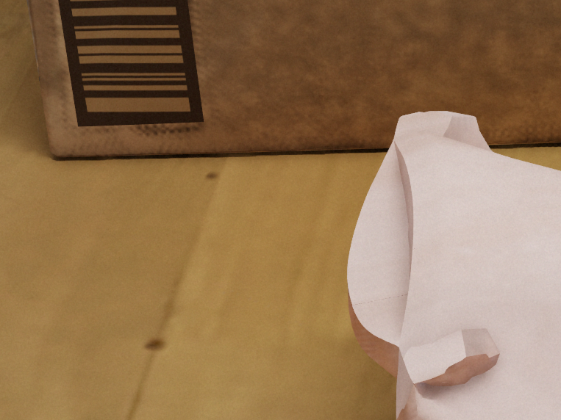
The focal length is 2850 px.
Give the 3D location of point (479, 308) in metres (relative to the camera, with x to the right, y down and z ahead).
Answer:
(0.045, 0.022, 0.639)

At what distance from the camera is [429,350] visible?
25.04 inches

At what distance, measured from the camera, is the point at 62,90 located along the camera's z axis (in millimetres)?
850

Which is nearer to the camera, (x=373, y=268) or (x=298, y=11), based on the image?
(x=373, y=268)

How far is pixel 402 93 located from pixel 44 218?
4.38 inches

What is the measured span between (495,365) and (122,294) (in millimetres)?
183

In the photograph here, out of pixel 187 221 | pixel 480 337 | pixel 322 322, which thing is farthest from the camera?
pixel 187 221

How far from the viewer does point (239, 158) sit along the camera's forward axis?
2.805ft

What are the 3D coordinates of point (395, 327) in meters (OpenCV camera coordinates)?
(0.026, 0.027, 0.647)

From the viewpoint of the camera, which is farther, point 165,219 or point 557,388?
point 165,219

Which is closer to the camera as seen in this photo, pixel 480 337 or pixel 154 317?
pixel 480 337

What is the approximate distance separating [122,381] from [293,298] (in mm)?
57

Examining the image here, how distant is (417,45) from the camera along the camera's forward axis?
0.824 metres

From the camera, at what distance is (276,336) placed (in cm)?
77.1

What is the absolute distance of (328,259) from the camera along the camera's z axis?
802 millimetres

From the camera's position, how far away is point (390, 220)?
679 mm

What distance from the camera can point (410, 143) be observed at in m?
0.690

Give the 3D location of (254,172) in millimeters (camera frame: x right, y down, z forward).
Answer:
(-8, -11, 847)

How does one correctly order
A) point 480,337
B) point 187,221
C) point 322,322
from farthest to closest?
point 187,221 → point 322,322 → point 480,337

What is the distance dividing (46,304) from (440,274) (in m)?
0.185

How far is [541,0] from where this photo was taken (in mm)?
811

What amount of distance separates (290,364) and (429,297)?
12.5 cm
